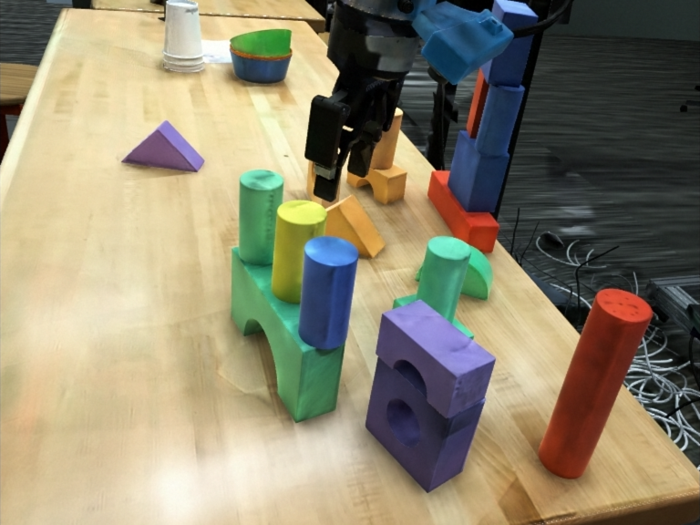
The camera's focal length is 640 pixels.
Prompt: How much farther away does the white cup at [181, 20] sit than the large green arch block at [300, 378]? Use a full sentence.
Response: The front-to-back separation from the large green arch block at [300, 378] back to the white cup at [181, 20] is 0.684 meters.

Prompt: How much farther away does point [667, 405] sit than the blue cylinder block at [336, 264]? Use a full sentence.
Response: The front-to-back separation from the blue cylinder block at [336, 264] back to point [667, 405] is 1.583 meters.

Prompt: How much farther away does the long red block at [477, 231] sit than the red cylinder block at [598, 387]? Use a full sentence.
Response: The front-to-back separation from the red cylinder block at [598, 387] back to the long red block at [477, 231] is 0.304 meters.

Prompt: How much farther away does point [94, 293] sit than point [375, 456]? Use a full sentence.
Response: The front-to-back separation from point [375, 456] back to point [94, 293] is 0.129 meters.

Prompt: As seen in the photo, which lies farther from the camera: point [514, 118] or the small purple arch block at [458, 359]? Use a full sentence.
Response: Of point [514, 118] and the small purple arch block at [458, 359], the one with the larger depth is point [514, 118].

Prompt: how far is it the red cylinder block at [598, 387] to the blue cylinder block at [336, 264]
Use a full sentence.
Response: The Euclidean distance from the red cylinder block at [598, 387] to the blue cylinder block at [336, 264] measures 0.201 meters.

